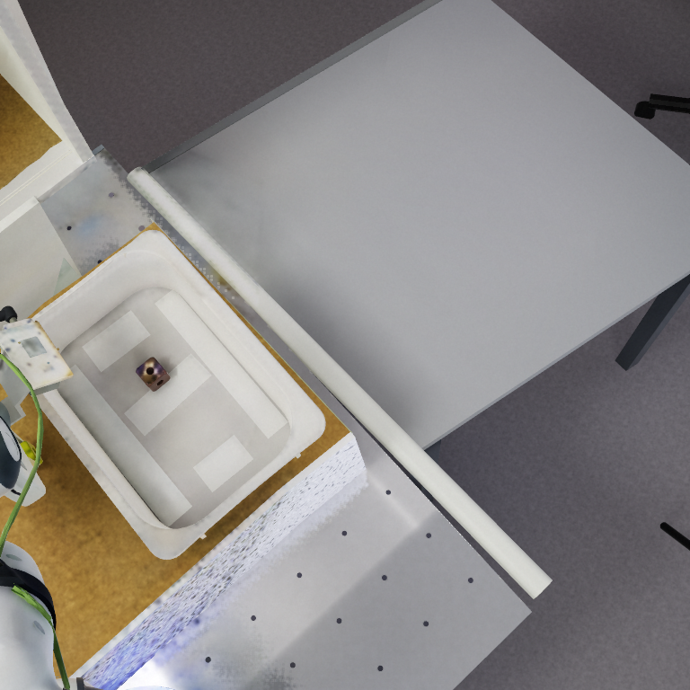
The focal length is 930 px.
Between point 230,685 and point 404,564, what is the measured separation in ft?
1.08

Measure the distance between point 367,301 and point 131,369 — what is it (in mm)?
444

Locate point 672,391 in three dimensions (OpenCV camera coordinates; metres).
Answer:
(0.835, 0.118, 2.382)

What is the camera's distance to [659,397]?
7.805 feet

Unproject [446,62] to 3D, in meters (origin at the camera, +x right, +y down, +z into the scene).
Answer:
(0.197, -0.546, 1.804)

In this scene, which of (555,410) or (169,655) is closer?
(169,655)

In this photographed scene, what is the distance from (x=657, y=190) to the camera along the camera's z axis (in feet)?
5.53

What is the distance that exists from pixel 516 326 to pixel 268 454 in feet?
1.69

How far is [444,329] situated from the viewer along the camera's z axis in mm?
1625

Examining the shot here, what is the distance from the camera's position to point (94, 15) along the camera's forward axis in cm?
289.1

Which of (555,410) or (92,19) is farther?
(92,19)

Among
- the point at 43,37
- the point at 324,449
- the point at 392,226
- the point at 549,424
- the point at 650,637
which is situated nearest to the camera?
the point at 324,449

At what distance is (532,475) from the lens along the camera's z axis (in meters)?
2.33

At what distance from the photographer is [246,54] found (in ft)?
9.21

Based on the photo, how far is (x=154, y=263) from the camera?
4.631 ft

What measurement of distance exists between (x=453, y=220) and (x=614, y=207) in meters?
0.29

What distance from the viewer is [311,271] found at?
1.68m
